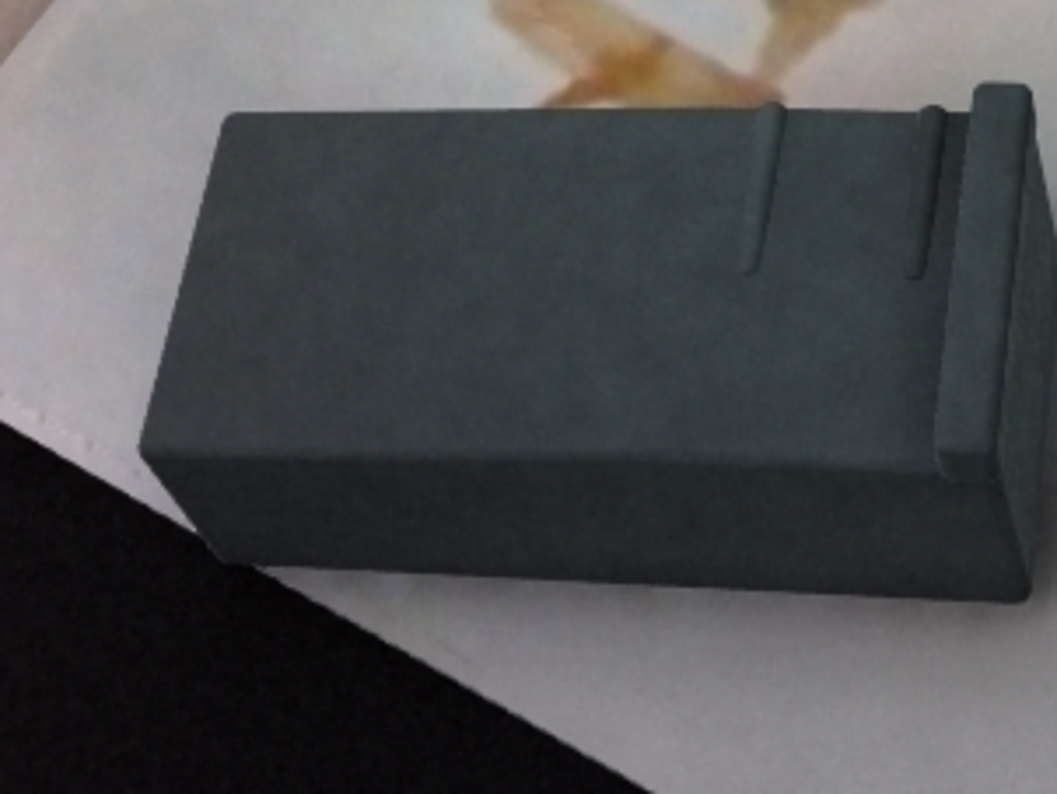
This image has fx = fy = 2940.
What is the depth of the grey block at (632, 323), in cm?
41.2
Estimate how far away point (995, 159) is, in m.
0.397
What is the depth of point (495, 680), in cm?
42.0
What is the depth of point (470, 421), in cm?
39.6
